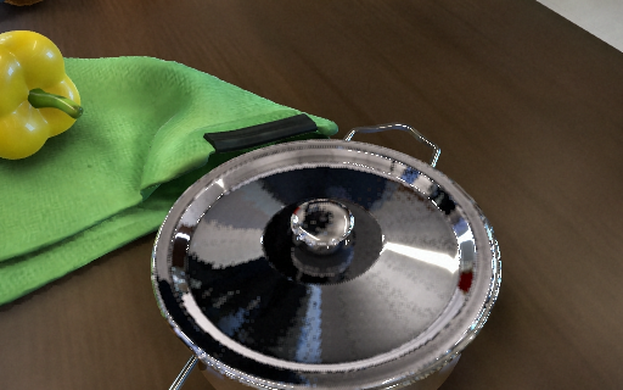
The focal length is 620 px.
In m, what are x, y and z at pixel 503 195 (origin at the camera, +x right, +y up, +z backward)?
(0.074, 0.000, -0.241)

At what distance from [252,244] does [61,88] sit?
125mm

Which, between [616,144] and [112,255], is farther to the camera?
[616,144]

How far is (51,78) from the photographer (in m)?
0.248

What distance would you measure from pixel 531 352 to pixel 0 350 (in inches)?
6.40

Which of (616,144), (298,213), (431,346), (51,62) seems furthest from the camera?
(616,144)

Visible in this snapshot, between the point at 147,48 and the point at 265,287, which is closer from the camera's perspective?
the point at 265,287

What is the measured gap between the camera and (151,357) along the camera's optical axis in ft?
0.622

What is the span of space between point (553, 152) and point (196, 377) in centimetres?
17.1

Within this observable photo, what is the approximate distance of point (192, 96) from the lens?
10.62 inches

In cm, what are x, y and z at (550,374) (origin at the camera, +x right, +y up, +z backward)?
(7.0, -5.3, -18.2)

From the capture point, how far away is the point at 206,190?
0.653ft

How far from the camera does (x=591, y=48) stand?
32.6cm

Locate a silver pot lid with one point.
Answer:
[286, 241]

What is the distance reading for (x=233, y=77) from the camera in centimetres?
31.2

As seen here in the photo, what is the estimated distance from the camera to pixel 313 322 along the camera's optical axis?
0.161 meters

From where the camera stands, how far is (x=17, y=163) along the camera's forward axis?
25.3 centimetres

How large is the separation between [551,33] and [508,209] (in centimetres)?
15.0
